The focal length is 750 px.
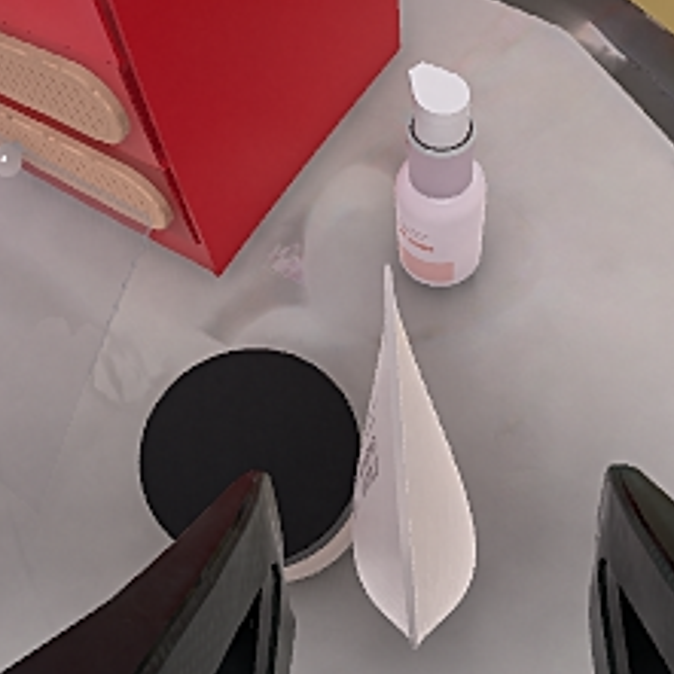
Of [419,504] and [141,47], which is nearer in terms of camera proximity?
[419,504]

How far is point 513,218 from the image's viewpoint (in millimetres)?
348

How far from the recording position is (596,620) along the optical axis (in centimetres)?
8.8

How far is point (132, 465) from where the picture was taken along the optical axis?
315mm

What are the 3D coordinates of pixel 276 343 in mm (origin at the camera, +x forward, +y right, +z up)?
(333, -27, -3)

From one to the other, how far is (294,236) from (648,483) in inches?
11.24

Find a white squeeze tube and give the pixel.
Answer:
[394,516]

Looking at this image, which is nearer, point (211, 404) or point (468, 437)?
point (211, 404)

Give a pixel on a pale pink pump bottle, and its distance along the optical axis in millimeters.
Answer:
(431, 190), 281 millimeters

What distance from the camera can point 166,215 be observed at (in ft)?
1.013

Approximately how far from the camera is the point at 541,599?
10.68 inches

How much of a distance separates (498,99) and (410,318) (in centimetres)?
14.1

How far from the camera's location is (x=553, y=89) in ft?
1.255

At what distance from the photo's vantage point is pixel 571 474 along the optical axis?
291 millimetres

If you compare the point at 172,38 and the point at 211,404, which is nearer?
the point at 172,38

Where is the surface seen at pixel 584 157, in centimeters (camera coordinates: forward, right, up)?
(36.0, 12.5, 9.2)

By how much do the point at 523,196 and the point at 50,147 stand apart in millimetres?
226

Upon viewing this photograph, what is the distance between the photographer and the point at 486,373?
31.5 centimetres

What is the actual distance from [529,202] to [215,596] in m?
0.314
